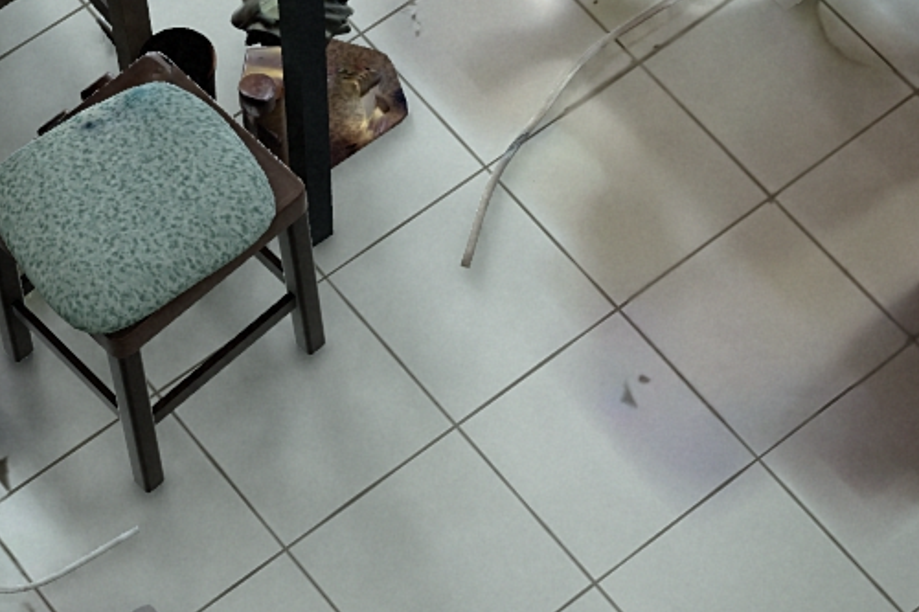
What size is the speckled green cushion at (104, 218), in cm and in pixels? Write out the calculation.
True size ~ 32.0 cm
Edges: (24, 272), (233, 132)
Size in pixels = sqrt((233 - 24)**2 + (272 - 132)**2) = 252 px
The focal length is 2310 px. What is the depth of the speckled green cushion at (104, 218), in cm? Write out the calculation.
Distance = focal length * true size / size in pixels = 2310 * 32.0 / 252 = 293.3 cm
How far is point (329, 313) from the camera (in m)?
3.37
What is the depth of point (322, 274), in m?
3.40
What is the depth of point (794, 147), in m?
3.51
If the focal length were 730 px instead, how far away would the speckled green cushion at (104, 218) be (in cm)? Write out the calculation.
Distance = focal length * true size / size in pixels = 730 * 32.0 / 252 = 92.7 cm
